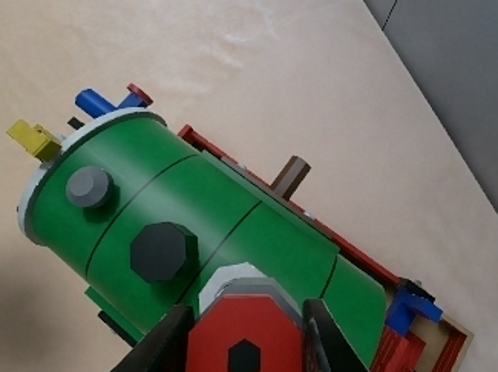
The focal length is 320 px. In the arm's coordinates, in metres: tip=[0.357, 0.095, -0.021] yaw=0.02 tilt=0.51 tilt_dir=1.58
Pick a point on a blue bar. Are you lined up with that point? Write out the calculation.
Blue bar: pixel (403, 313)
Spot straight below the gripper: (261, 294)
Gap right in the picture ≈ 0.114 m
Gap up in the picture ≈ -0.029 m
Picture right, in the arm's axes = (cos(yaw), sin(yaw)) = (cos(0.02), sin(0.02)) = (1.000, 0.020)
Picture up, in the arm's axes = (-sin(yaw), cos(yaw)) = (-0.020, 1.000)
Move = gap right × picture right + gap up × picture up = 0.114 × (1.000, 0.020) + (-0.029) × (-0.020, 1.000) = (0.115, -0.027) m
Goal = tip + move = (0.357, 0.095) + (0.115, -0.027) = (0.472, 0.068) m
Distance to move = √(0.115² + (-0.027)²) = 0.118 m
Lined up (within 0.02 m)? 0.118 ≥ 0.02, so no
